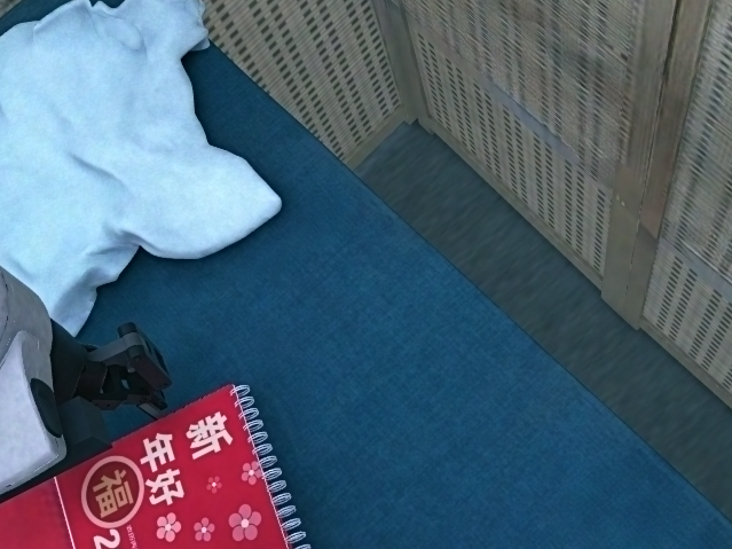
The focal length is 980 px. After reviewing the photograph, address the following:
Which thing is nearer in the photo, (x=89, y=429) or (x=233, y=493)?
(x=89, y=429)

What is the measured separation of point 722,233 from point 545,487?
45.8 centimetres

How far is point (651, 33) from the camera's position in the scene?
862 mm

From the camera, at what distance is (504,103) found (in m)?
1.290

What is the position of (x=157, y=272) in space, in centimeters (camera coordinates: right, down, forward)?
(-17.3, -0.2, 81.8)

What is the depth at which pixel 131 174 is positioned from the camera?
803 mm

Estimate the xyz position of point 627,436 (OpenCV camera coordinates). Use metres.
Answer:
(0.186, 0.115, 0.690)

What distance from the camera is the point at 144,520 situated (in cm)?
65.7

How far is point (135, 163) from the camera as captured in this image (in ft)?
2.663

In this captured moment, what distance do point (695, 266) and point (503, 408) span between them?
51.7 centimetres

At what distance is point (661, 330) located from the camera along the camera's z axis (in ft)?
4.545

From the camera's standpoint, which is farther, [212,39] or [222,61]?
[212,39]

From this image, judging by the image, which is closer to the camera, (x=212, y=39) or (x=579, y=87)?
(x=579, y=87)

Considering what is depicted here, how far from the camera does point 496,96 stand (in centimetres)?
129.7

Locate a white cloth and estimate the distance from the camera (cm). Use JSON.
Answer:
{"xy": [78, 85], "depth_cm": 86.5}

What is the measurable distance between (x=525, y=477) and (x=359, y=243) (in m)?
0.229

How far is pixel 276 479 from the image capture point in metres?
0.729

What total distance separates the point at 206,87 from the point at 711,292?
64.1cm
